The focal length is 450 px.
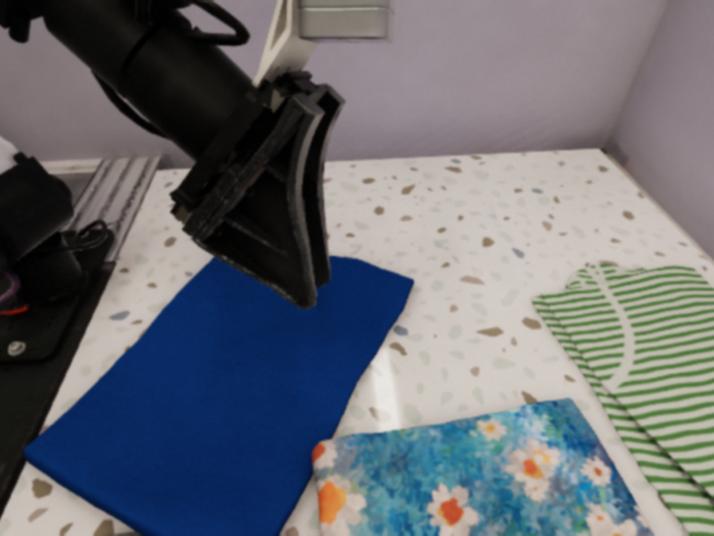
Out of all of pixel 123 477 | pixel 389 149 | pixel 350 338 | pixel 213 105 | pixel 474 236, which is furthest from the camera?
pixel 389 149

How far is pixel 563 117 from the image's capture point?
0.722 metres

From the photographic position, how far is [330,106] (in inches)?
10.39

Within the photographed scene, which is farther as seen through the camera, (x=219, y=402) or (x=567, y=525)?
(x=219, y=402)

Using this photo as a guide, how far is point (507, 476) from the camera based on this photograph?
335 mm

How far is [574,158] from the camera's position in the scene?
0.707 m

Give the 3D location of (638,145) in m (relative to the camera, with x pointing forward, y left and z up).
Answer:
(0.682, -0.423, 0.185)

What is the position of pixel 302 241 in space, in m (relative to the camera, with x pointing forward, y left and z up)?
(0.253, 0.031, 0.015)

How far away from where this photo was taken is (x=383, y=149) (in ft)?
2.406

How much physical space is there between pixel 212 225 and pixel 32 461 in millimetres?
271

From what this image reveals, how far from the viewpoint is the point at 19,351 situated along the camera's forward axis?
0.424 metres

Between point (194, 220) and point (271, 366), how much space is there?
0.716 ft

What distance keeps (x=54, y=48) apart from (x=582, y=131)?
0.798 m

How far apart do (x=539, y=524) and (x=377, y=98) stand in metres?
0.571

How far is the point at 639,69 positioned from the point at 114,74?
727 millimetres

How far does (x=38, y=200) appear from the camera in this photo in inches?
15.84

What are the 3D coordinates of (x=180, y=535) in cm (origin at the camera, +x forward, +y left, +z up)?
(28.9, 11.6, -17.5)

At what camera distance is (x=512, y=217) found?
59.8cm

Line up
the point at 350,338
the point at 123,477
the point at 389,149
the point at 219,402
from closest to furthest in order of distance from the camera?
the point at 123,477 < the point at 219,402 < the point at 350,338 < the point at 389,149

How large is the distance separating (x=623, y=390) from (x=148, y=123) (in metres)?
0.432

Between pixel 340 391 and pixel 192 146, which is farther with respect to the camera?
pixel 340 391

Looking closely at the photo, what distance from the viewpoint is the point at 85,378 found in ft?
1.376
